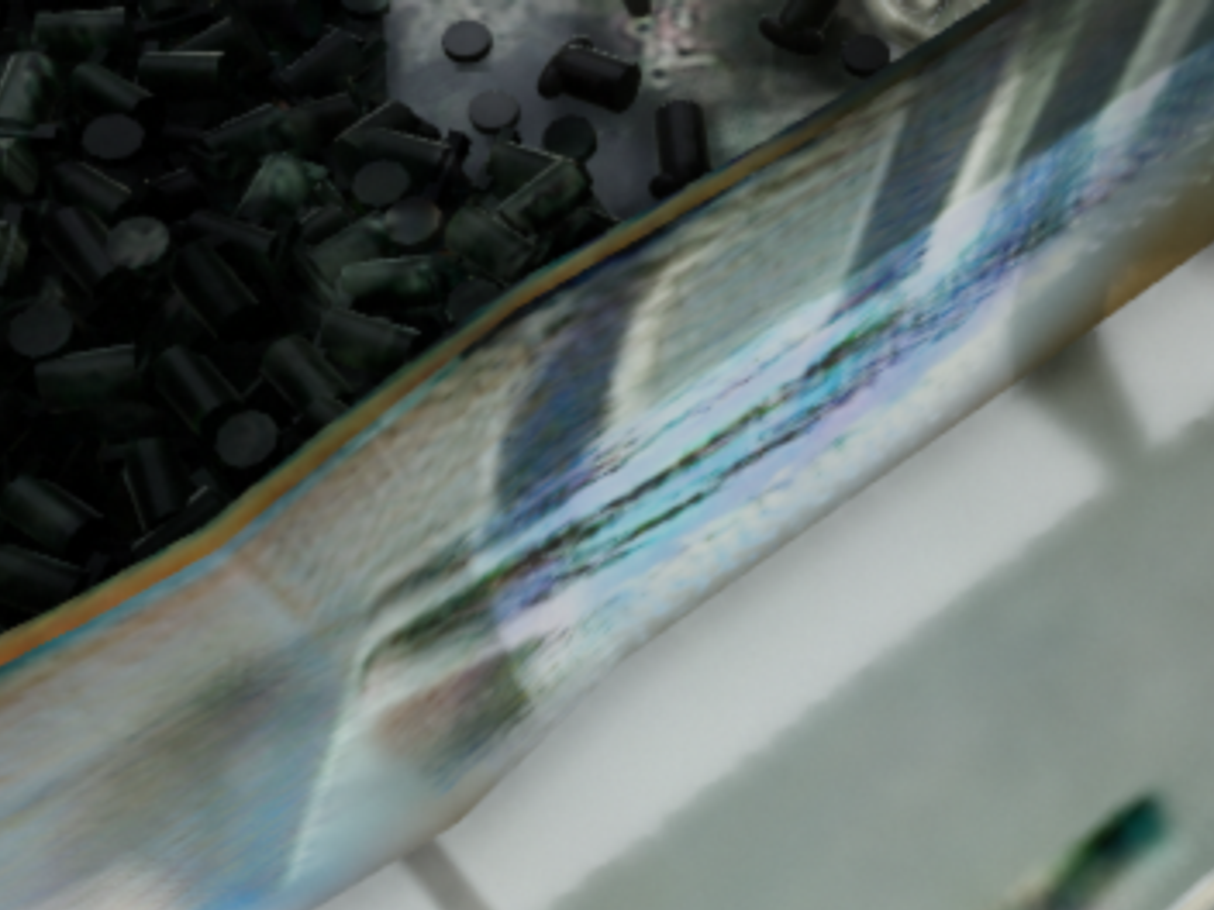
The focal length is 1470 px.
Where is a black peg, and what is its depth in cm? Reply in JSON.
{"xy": [198, 263], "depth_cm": 22.8}
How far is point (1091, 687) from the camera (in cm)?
24.2
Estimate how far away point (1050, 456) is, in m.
0.260
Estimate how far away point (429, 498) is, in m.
0.154
